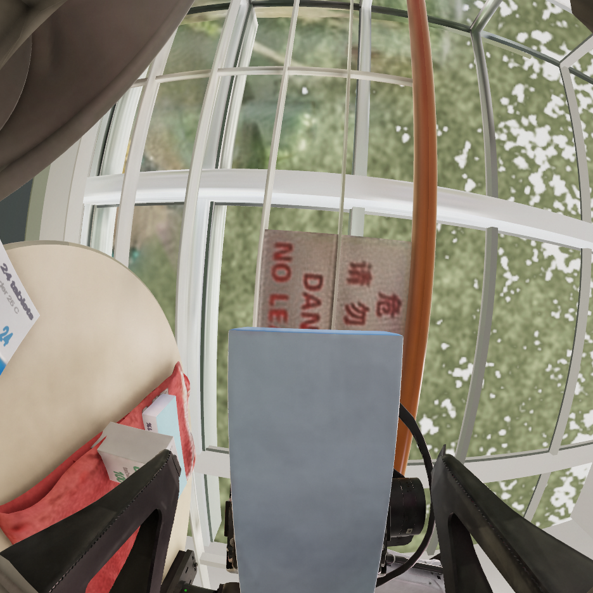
By what amount is the point at 39,482 deeper than the point at 153,507? roughly 9.9cm
In terms of distance from the camera, does the point at 113,68 exceed the point at 486,508? Return a boolean. true
In this picture, how far from the camera is the point at 75,30? roughly 35.9cm
Find the real distance, not the image one, between the point at 244,462 and the point at 113,68. roughly 69.8cm
What's the camera depth reading for the point at 244,462? roughly 8.7cm
So how far away from us is the point at 235,510 in this picture? roughly 8.6cm
Now find how far the point at 75,30 is from the point at 153,507. roughly 71.5cm
